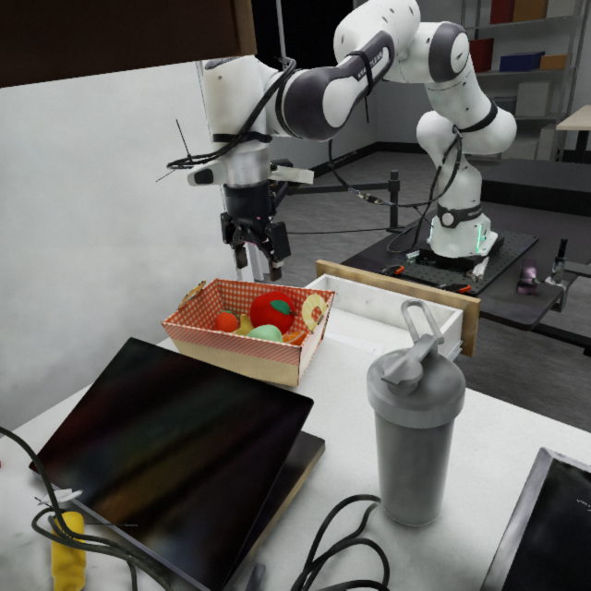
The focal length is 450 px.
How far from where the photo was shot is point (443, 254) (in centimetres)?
131.2

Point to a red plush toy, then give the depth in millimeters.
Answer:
[260,312], 813 millimeters

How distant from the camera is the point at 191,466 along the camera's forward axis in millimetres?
561

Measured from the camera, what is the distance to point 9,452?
69.4 cm

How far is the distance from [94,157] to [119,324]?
1.073 feet

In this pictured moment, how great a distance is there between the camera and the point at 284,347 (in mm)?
699

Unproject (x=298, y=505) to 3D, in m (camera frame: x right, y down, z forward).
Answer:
(0.004, 0.262, 0.564)

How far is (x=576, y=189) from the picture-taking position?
1591 mm

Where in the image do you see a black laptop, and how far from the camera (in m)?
(185, 460), 0.570 m

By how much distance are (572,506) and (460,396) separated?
0.772ft

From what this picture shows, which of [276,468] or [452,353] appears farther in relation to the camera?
[452,353]

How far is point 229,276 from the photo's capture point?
113.4 centimetres

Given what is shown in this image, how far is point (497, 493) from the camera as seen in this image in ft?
1.810

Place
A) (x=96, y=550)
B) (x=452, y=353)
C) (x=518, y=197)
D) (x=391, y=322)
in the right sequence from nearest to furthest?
(x=96, y=550) < (x=452, y=353) < (x=391, y=322) < (x=518, y=197)

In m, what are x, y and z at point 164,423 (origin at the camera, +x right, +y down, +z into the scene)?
(-0.178, 0.174, 0.615)

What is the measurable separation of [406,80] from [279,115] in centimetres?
41.6

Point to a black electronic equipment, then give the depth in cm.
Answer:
(298, 587), 42.3 cm

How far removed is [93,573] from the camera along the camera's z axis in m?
0.514

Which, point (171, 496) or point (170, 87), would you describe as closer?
point (171, 496)

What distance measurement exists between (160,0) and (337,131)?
1.392ft
